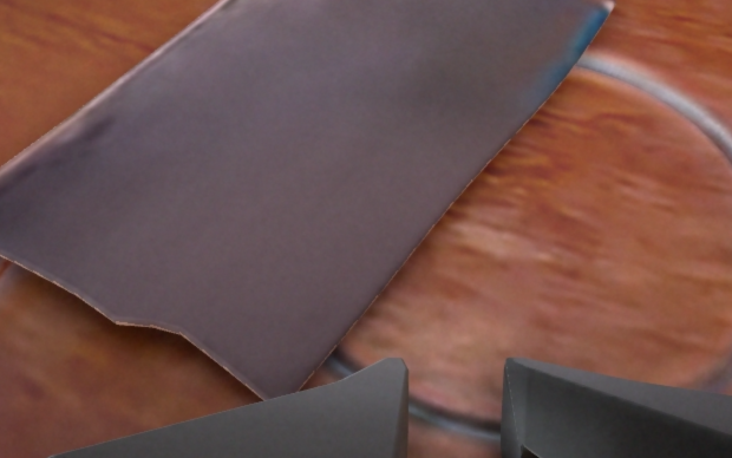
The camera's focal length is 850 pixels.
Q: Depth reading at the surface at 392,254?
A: Around 13.7 centimetres.
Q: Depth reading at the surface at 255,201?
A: Around 13.8 centimetres.
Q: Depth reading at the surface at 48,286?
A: Around 13.4 centimetres.
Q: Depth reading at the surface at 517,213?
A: Around 14.6 centimetres.
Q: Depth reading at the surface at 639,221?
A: Around 14.5 centimetres.
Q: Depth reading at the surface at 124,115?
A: Around 15.2 centimetres.
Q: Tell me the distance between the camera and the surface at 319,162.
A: I'd say 14.4 centimetres.
